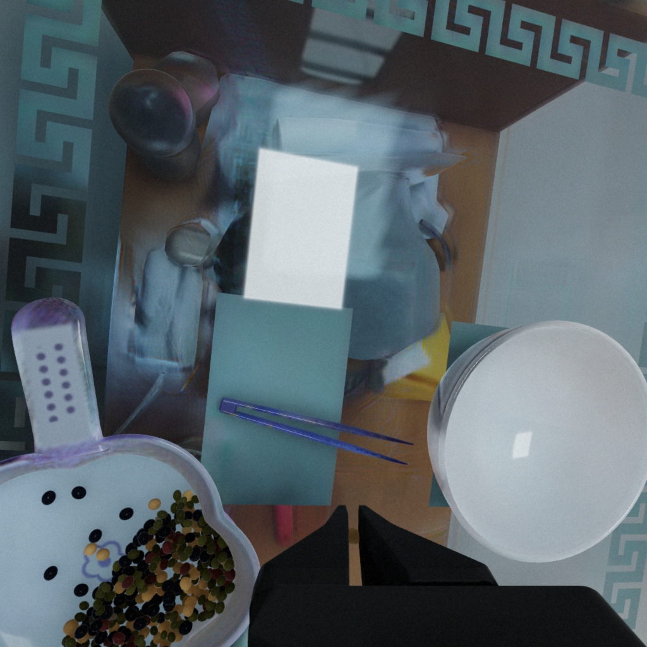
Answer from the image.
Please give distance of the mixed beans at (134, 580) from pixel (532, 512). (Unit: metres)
Around 0.217 meters, point to point.
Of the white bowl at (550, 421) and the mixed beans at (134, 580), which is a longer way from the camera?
The white bowl is deeper.
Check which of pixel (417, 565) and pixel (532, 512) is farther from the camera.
Pixel (532, 512), by depth.
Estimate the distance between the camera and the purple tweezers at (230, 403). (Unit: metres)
That's 0.211 meters.
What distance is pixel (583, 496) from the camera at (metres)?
That's 0.220 meters.
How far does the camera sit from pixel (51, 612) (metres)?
It's 0.205 meters away.
